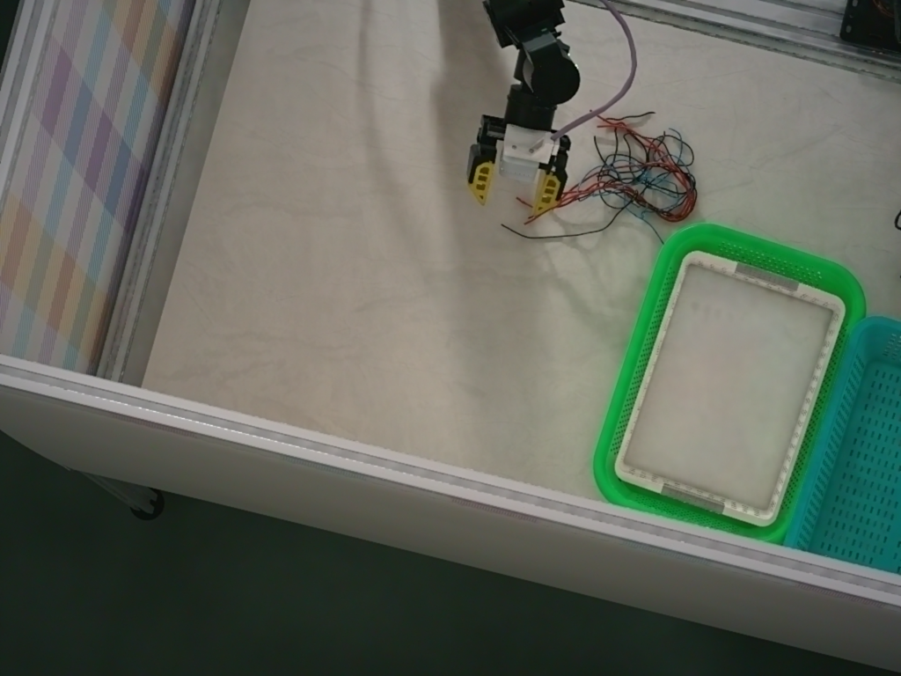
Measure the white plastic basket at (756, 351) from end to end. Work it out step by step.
Actual size: about 30.0 cm
Edge pixels: (691, 504), (768, 271)
Apparent size = sqrt((768 - 691)^2 + (504 - 271)^2) = 245 px
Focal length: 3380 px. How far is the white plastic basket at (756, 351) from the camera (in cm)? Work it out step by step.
Distance = focal length * actual size / apparent size = 3380 * 30.0 / 245 = 413.9 cm
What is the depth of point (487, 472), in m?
4.259
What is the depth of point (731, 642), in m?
4.977
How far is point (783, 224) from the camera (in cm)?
429.0
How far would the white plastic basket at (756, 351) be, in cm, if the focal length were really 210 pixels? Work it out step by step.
Distance = focal length * actual size / apparent size = 210 * 30.0 / 245 = 25.7 cm
